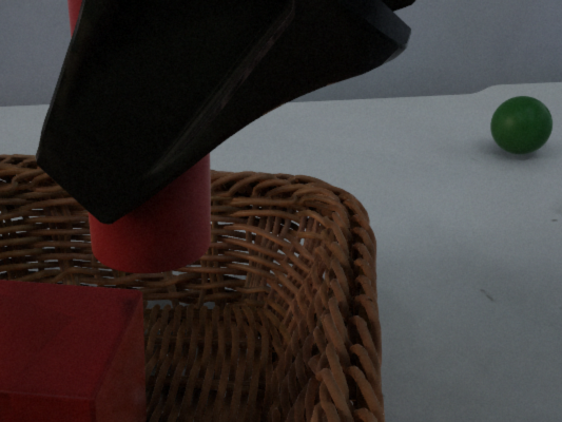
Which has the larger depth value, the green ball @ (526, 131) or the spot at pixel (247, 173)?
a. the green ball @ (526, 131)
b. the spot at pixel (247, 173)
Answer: a. the green ball @ (526, 131)
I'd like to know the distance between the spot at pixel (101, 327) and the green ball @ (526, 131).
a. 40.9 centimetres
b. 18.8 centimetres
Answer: a. 40.9 centimetres
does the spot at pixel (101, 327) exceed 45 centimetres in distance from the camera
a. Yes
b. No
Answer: b. No
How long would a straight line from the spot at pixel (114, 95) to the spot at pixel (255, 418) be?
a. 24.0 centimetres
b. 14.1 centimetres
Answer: b. 14.1 centimetres
